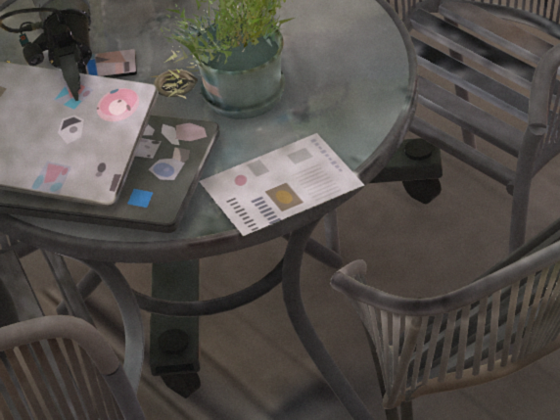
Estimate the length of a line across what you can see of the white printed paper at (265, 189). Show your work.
True size ~ 20.6 cm
Edge pixels: (220, 209), (340, 158)
Apparent size = sqrt((340 - 220)**2 + (209 - 158)**2) = 130 px
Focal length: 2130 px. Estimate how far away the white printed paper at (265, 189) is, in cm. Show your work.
Distance = focal length * true size / apparent size = 2130 * 20.6 / 130 = 337.5 cm
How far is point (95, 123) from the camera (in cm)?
324.2
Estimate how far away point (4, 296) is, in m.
3.40
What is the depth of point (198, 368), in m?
3.82
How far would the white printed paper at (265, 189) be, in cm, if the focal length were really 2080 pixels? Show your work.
Distance = focal length * true size / apparent size = 2080 * 20.6 / 130 = 329.6 cm
